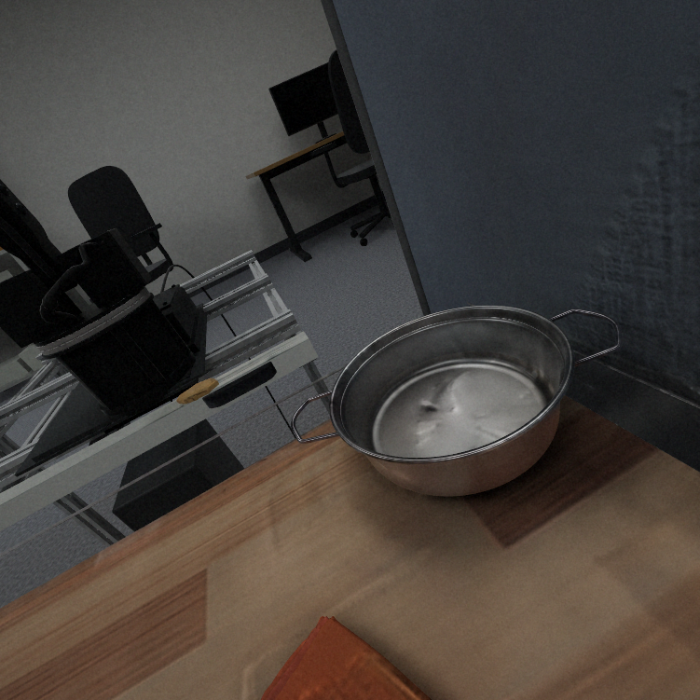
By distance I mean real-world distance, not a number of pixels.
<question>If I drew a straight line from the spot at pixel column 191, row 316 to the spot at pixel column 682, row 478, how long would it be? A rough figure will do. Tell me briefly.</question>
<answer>Roughly 43 centimeters in a straight line.</answer>
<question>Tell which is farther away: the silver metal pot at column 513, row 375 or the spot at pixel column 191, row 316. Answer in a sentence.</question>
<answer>The spot at pixel column 191, row 316 is more distant.</answer>
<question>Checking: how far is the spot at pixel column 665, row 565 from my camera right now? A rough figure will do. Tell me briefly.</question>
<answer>Close to 10 centimeters.</answer>
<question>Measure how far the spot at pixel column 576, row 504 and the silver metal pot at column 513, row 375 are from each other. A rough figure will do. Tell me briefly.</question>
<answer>approx 7 centimeters</answer>
